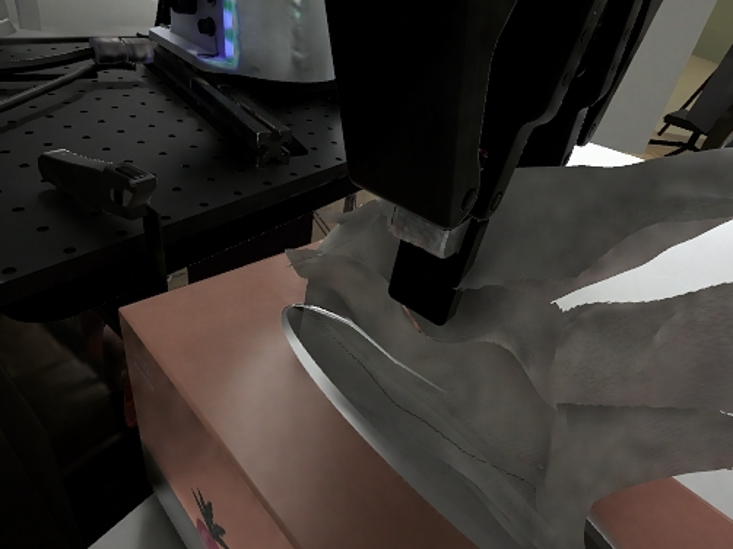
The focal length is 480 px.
From where the camera stands, is the spot at pixel (613, 505) or the spot at pixel (323, 196) closer?
The spot at pixel (613, 505)

Depth of the spot at pixel (520, 371) from the viewer?
13.8 centimetres

What distance separates the spot at pixel (107, 83) from the camera?
52.5 centimetres

The spot at pixel (625, 412) is how far from the camera?
12.3 centimetres

Which has more distance from the camera: the spot at pixel (716, 386) or the spot at pixel (618, 60)?
The spot at pixel (618, 60)

